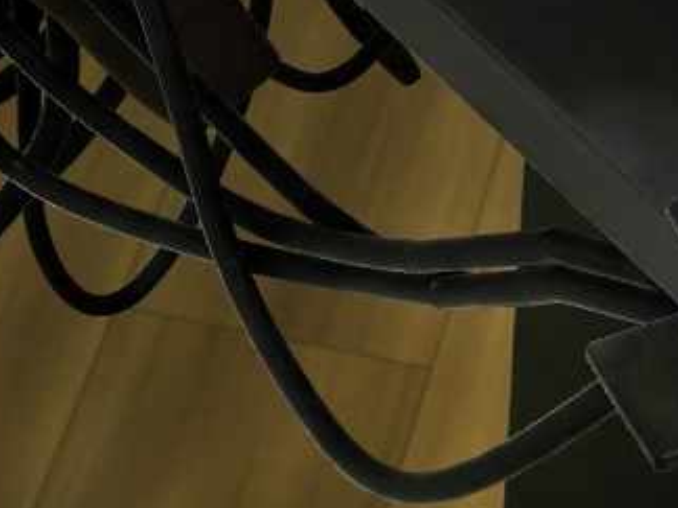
[request] Depth of the black tubes at 633,304 from the viewer?
[reply] I'd estimate 40.6 centimetres.
[request] distance from camera to the surface at 373,197?
[reply] Approximately 133.2 centimetres.
[request] Need depth of the surface at 660,109 from the camera.
[reply] Depth: 36.0 centimetres.
[request] Depth to the surface at 538,272, please.
[reply] I'd estimate 42.7 centimetres.
